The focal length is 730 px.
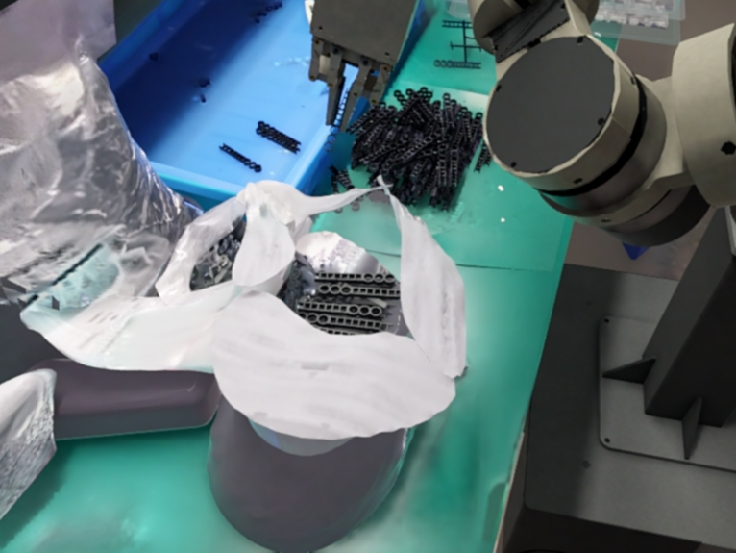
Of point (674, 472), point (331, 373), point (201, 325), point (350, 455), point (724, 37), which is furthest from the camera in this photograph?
point (674, 472)

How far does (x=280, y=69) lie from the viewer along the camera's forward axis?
98.5cm

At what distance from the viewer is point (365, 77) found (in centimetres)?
66.0

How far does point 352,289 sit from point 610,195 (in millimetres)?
271

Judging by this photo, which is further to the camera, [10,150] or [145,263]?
[145,263]

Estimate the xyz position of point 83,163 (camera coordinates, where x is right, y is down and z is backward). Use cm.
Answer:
(-23.4, -9.2, -59.5)

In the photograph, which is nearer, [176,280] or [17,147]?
[17,147]

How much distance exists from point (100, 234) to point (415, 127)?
15.85 inches

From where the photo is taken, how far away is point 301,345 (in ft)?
1.688

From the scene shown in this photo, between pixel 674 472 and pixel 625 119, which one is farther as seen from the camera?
pixel 674 472

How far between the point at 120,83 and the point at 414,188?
45.0 centimetres

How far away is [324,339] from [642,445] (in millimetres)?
780

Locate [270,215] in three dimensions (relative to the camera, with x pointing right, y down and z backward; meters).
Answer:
(-0.077, -0.048, -0.570)

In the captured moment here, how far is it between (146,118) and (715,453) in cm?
95.6

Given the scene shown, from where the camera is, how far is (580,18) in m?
0.378

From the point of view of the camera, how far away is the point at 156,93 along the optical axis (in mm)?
951

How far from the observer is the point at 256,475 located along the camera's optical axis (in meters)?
0.552

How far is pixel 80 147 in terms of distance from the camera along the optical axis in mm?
596

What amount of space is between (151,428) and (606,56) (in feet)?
1.551

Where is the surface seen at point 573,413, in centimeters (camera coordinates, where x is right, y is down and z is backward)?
(33.0, 21.9, -116.5)

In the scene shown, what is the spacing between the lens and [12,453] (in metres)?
0.566

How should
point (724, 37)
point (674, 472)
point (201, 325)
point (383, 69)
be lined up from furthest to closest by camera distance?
point (674, 472)
point (383, 69)
point (201, 325)
point (724, 37)

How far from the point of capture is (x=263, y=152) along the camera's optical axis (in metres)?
0.875
